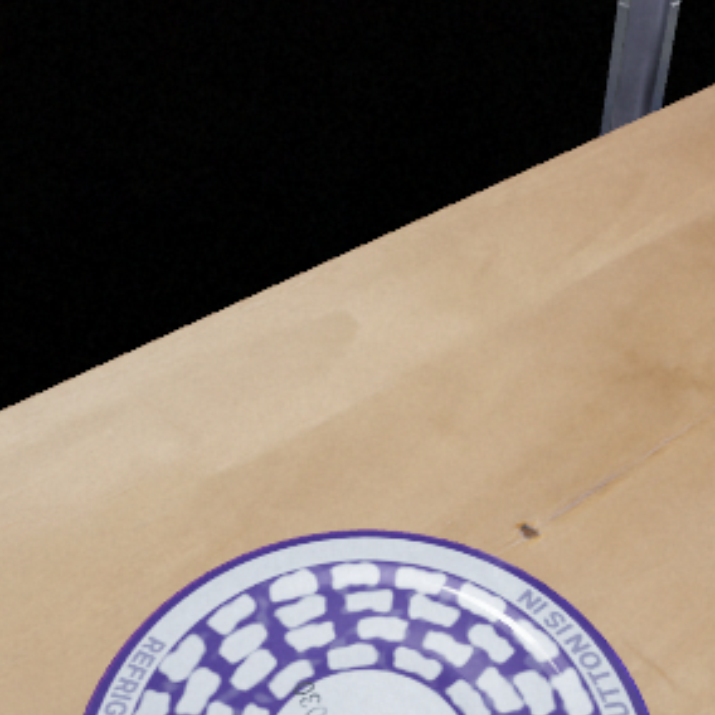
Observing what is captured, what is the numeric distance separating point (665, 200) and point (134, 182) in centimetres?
34.8

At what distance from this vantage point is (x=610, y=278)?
41.4 centimetres

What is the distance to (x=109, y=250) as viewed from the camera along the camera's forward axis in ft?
2.261

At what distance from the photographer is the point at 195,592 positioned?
0.131m

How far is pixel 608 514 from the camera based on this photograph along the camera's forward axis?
32.1 centimetres

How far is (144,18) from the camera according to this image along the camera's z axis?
0.617 meters

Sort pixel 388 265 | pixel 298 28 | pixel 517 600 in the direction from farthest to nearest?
pixel 298 28 → pixel 388 265 → pixel 517 600

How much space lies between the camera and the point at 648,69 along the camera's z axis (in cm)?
78.2

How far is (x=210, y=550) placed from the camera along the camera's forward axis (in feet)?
1.023

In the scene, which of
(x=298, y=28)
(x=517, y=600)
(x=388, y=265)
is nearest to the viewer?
(x=517, y=600)

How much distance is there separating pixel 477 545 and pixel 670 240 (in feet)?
0.603

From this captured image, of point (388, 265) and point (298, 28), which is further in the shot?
point (298, 28)

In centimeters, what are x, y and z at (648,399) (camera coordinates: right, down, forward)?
(9.9, 1.4, 36.0)

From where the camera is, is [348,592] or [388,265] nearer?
[348,592]

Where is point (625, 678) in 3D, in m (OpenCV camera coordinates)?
(0.031, 0.037, 0.121)

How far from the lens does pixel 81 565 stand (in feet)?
1.010

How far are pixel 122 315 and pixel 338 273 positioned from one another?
0.340m

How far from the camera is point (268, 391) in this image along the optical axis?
36.5 centimetres

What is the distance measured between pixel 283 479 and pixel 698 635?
0.431 feet

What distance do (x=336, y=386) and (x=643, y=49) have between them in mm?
513

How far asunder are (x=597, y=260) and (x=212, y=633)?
325 mm

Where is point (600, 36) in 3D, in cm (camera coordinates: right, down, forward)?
(18.6, -24.4, 82.4)
